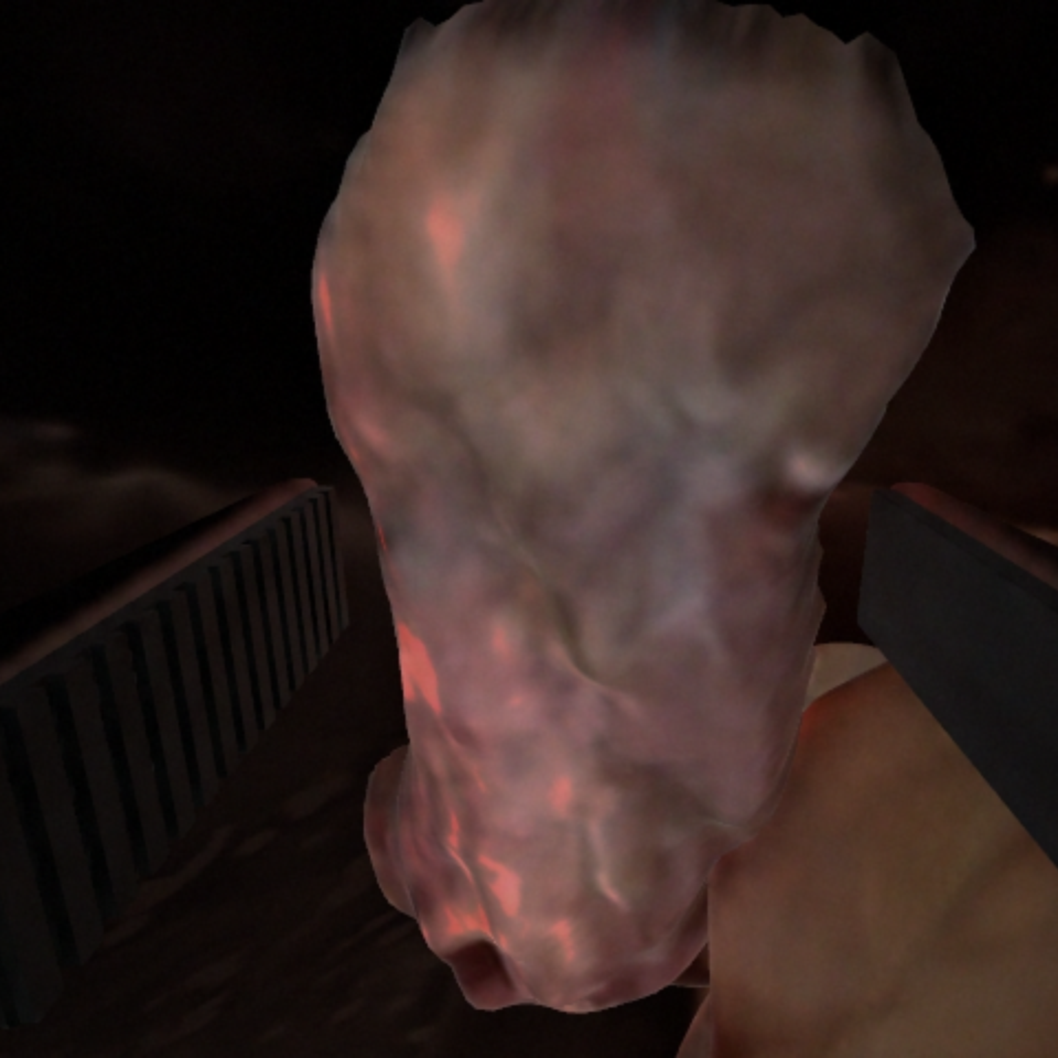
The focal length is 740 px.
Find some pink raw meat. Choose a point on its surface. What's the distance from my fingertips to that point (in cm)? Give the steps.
Where the fingertips would meet: pixel (604, 531), depth ≈ 11.5 cm
Pink raw meat: pixel (697, 329), depth ≈ 8.1 cm
Ahead = object depth - fingertip depth = 8.1 - 11.5 = -3.4 cm
Right of the fingertips ≈ 1.0 cm
Down from the fingertips ≈ -2.2 cm
Straight-line distance = √(ahead² + right² + down²) = √((-3.4)² + 1.0² + (-2.2)²) = 4.2 cm
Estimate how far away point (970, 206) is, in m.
0.109
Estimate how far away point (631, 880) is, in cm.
12.5
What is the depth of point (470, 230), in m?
0.083
